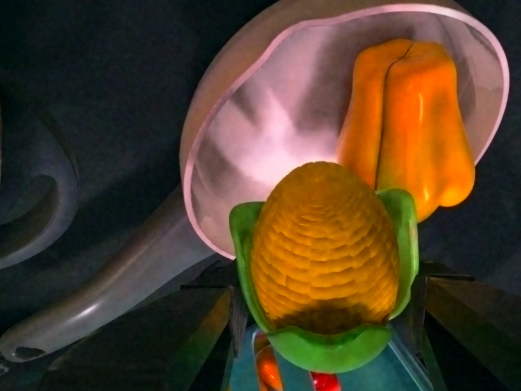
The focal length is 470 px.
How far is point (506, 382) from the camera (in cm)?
8.3
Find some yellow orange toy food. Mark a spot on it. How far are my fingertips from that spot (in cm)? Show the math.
Where the fingertips would meet: pixel (323, 263), depth ≈ 15.1 cm
Yellow orange toy food: pixel (423, 145), depth ≈ 14.6 cm
Ahead = object depth - fingertip depth = 14.6 - 15.1 = -0.5 cm
Right of the fingertips ≈ 3.1 cm
Down from the fingertips ≈ -3.7 cm
Straight-line distance = √(ahead² + right² + down²) = √((-0.5)² + 3.1² + (-3.7)²) = 4.9 cm
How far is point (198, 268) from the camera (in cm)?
23.1
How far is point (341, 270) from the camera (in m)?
0.097
